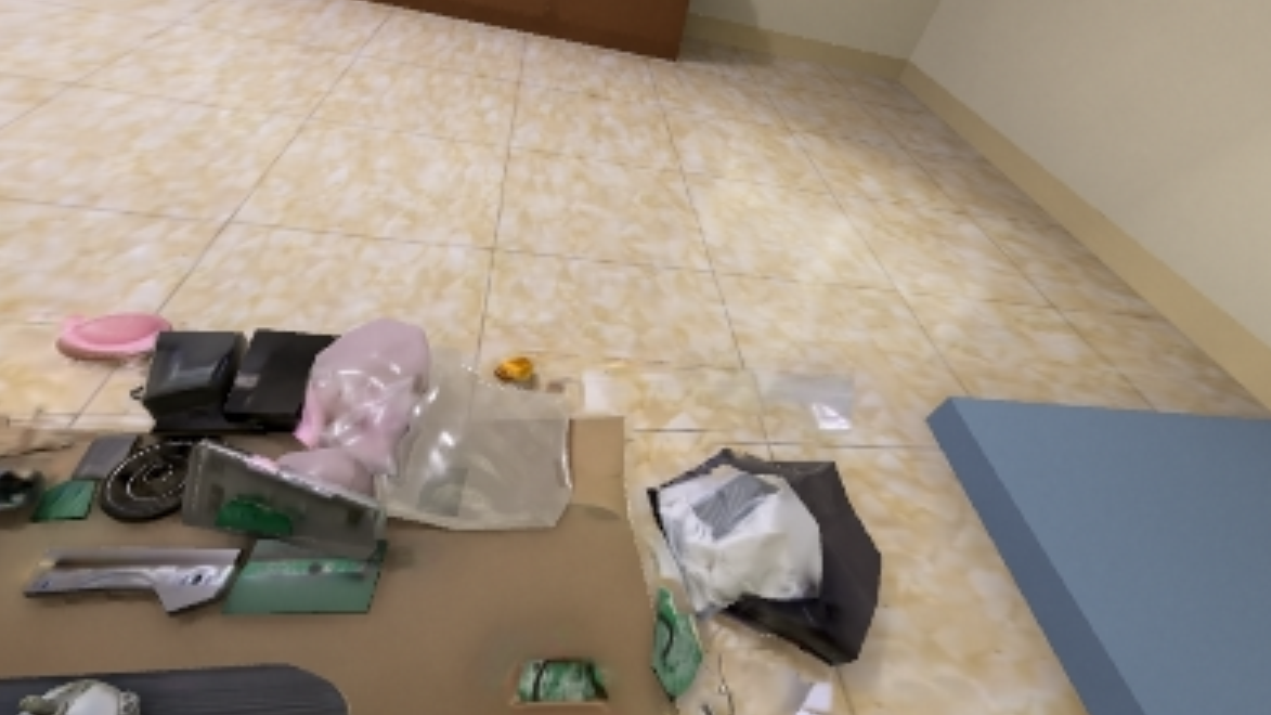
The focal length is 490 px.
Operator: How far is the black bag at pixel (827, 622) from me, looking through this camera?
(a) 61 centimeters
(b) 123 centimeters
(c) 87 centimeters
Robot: a
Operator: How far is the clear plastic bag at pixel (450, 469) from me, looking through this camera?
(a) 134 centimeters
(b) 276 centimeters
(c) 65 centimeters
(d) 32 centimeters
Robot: c
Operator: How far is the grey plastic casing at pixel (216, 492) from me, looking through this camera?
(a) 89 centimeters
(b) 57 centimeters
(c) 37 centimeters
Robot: b
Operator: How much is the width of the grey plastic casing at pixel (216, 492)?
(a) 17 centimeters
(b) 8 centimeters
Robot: b
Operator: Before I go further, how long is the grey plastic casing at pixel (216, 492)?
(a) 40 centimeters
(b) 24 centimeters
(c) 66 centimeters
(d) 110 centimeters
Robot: b
